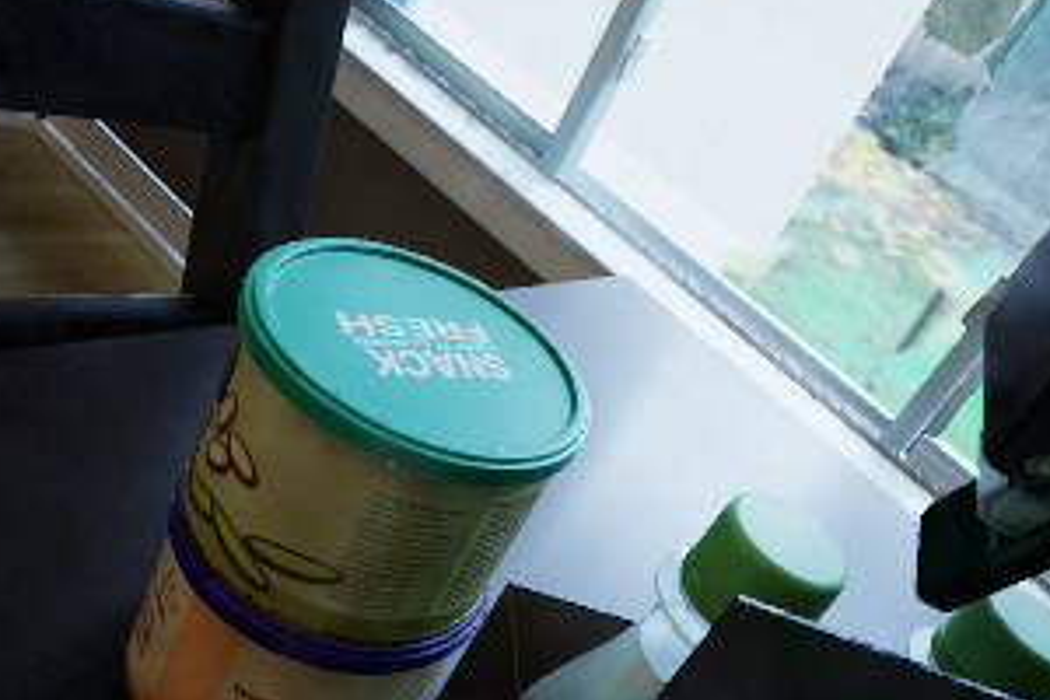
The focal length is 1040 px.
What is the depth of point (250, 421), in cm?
22.7
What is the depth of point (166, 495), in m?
0.346
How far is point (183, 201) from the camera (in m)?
1.776
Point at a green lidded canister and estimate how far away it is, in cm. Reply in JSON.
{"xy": [334, 540], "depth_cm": 23.0}
